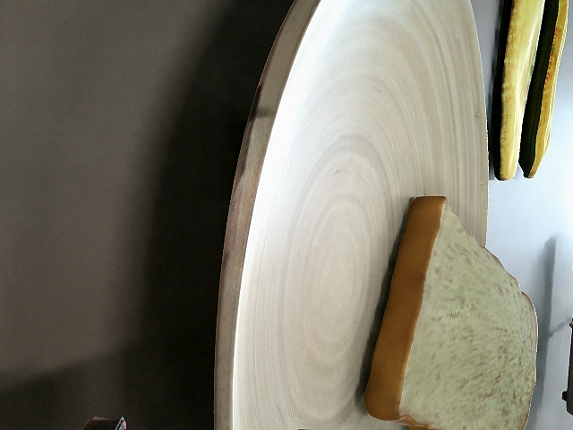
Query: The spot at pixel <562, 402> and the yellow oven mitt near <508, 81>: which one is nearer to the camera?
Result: yellow oven mitt near <508, 81>
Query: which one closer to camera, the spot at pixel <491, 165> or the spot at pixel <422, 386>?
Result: spot at pixel <422, 386>
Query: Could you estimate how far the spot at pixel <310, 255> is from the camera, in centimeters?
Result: 31.3
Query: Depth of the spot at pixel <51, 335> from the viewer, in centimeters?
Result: 20.5
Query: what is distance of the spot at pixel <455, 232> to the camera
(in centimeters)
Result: 40.5
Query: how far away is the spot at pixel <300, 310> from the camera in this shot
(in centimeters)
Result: 30.8
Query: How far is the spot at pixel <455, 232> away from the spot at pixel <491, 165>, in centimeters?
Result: 31.6
